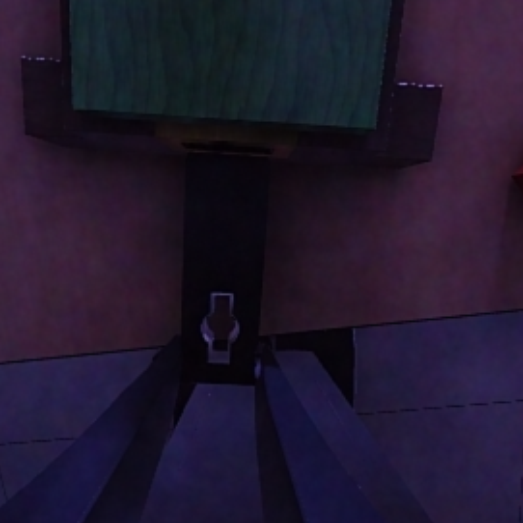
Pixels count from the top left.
Question: teleop here, will the black flat bar fit between the pads at 0.05 meters open?
Answer: Yes.

Question: Estimate the actual length of the black flat bar. (Unit: meters)
Answer: 0.075

Question: Let me know the depth of the black flat bar. (Unit: meters)
Answer: 0.092

